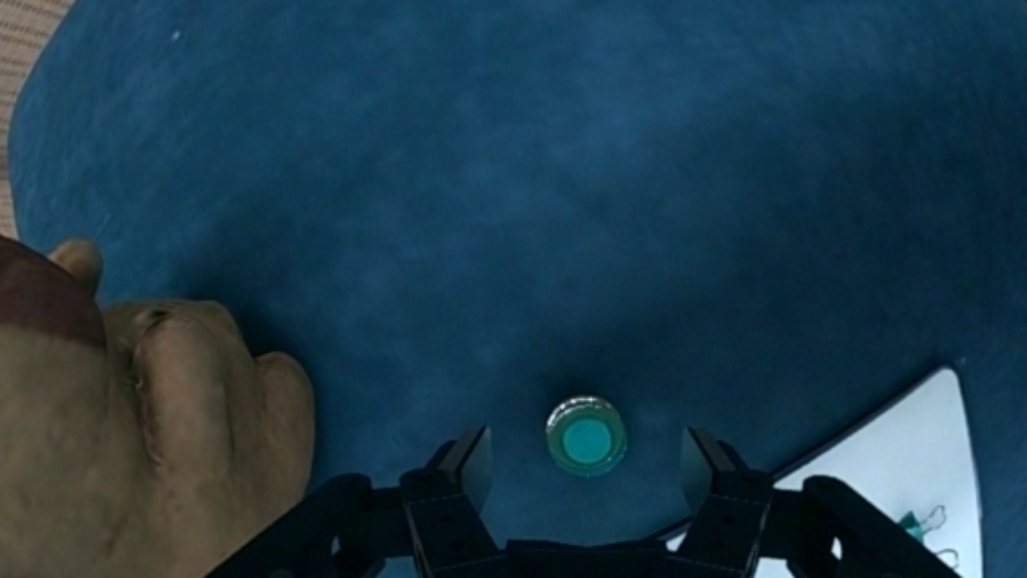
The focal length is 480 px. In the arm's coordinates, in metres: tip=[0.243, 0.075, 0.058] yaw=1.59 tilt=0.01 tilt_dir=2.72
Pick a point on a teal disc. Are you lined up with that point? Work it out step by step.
Teal disc: at (582, 424)
Going straight down, the gripper lands at: (586, 430)
Offset right in the image ≈ -0.002 m
Offset up in the image ≈ 0.002 m
Image right, in the arm's axes = (cos(yaw), sin(yaw)) = (cos(1.59), sin(1.59)) = (-0.019, 1.000)
Image up, in the arm's axes = (-sin(yaw), cos(yaw)) = (-1.000, -0.019)
Move = offset right · image right + offset up · image up = -0.002 · (-0.019, 1.000) + 0.002 · (-1.000, -0.019) = (-0.002, -0.002) m
Target = tip + move = (0.243, 0.075) + (-0.002, -0.002) = (0.241, 0.073) m
Distance to move = √((-0.002)² + (-0.002)²) = 0.003 m
Lined up (within 0.02 m)? 0.003 < 0.02, so yes
